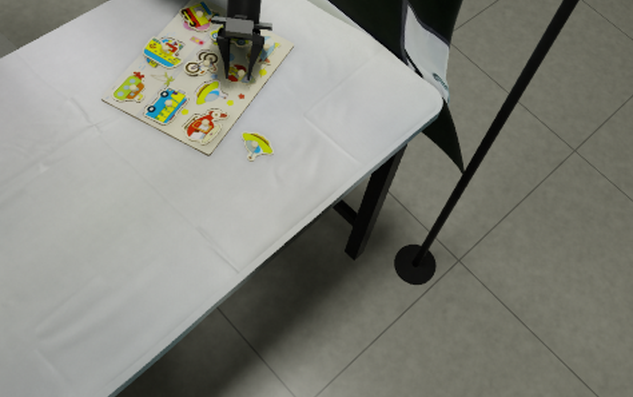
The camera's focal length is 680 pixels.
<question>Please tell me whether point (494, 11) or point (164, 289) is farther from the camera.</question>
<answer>Point (494, 11).</answer>
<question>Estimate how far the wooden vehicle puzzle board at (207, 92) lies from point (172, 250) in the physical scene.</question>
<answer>30.9 centimetres.</answer>
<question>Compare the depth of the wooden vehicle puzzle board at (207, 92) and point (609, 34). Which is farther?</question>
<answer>Point (609, 34).</answer>
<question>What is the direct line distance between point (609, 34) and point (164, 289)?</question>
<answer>207.2 centimetres.</answer>
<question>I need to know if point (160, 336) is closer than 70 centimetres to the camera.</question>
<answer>No.</answer>
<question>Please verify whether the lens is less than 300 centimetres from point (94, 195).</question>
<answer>Yes.</answer>
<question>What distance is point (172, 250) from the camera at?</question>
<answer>110.5 centimetres.</answer>
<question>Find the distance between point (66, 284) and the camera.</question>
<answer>106.4 centimetres.</answer>
